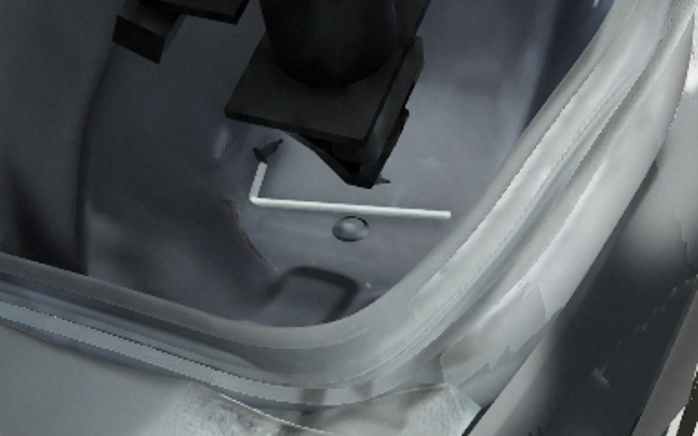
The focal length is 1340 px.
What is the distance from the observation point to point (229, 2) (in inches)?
23.70

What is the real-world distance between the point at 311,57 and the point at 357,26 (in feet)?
0.08

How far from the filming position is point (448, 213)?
2.308 feet

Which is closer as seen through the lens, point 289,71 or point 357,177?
point 289,71

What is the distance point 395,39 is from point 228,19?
75mm

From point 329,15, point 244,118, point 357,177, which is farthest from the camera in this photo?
point 357,177

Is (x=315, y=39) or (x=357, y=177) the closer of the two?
(x=315, y=39)

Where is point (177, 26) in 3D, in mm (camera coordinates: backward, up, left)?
(-629, 89, 80)

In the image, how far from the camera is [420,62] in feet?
2.04

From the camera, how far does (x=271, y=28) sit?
22.52 inches

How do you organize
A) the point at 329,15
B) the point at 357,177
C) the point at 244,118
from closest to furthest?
the point at 329,15, the point at 244,118, the point at 357,177

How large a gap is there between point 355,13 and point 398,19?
0.05 metres

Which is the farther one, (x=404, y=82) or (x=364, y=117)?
(x=404, y=82)

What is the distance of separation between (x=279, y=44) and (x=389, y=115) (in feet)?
0.20

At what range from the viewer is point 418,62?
2.040ft

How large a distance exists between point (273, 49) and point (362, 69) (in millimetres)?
41

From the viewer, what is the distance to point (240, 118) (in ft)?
1.93

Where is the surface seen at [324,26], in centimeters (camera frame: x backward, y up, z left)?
(-55.4, 7.9, 1.0)

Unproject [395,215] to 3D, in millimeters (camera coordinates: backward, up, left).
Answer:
(-712, 1, -25)

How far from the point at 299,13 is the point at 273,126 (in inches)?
2.19

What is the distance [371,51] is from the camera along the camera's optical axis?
576 mm

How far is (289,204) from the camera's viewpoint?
72.7 cm

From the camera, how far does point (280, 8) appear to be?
55.2cm
